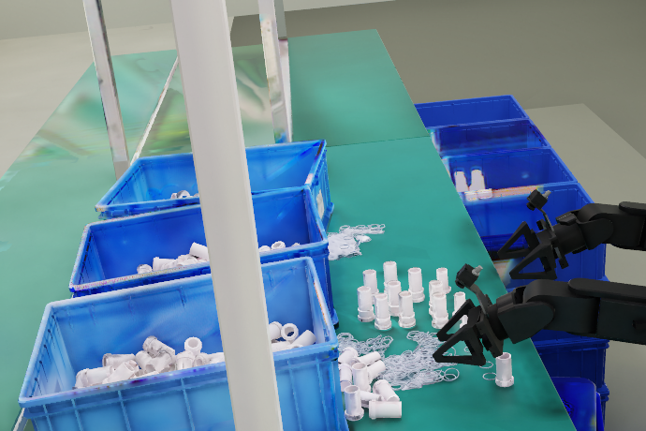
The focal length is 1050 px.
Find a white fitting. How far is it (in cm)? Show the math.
Pixel: (355, 413)
Opposite edges: (353, 385), (354, 420)
Size in the image = √((354 - 353)² + (420 - 385)²) = 35 px
Actual size ≈ 5.5 cm
Depth = focal length × actual size / size in the image = 1050 × 5.5 / 35 = 165.0 cm
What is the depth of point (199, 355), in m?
1.738
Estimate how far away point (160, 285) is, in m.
1.792
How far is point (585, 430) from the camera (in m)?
2.152
